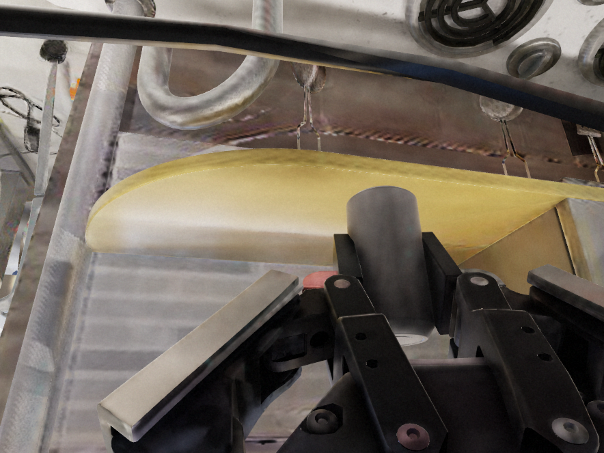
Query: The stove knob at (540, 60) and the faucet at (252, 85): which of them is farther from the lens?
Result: The stove knob.
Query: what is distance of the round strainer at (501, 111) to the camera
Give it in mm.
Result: 407 mm.
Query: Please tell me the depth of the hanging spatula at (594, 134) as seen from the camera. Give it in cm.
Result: 42.1 cm.
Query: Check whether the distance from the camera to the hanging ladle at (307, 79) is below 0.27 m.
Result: No.
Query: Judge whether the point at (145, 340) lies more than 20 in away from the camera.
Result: No.
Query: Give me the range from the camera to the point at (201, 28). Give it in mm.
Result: 44 mm.
